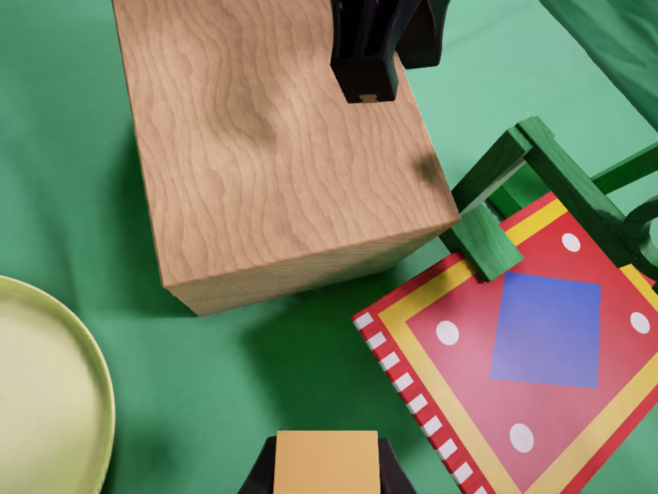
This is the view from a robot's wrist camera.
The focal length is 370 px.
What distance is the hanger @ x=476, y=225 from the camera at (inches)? 8.1
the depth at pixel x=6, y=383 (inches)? 8.4
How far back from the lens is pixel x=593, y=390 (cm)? 18.7
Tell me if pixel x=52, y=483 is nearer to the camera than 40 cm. Yes.
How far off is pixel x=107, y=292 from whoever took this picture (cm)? 24.0
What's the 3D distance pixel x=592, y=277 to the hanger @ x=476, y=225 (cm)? 7.7
